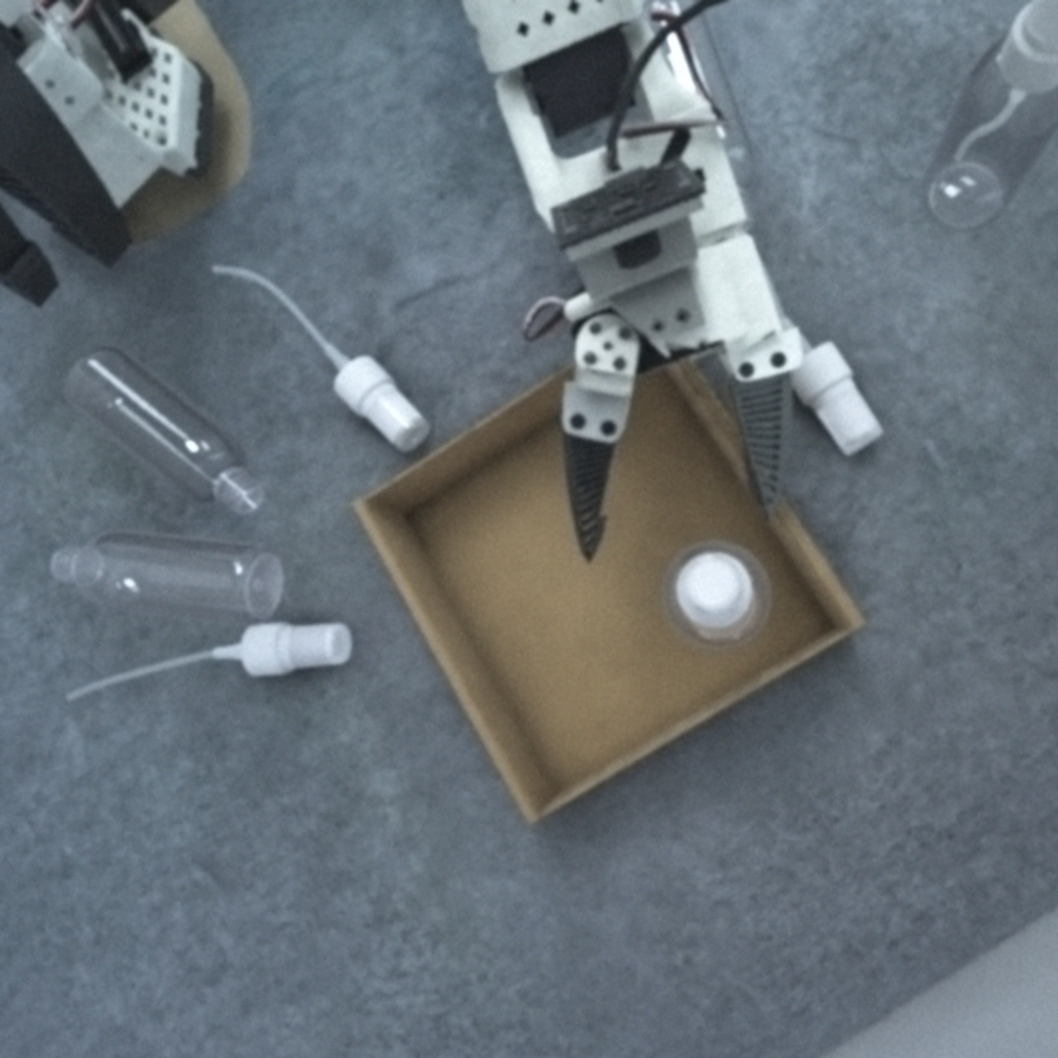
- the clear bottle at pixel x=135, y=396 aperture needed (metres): 0.038
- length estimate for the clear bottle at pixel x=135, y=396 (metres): 0.107
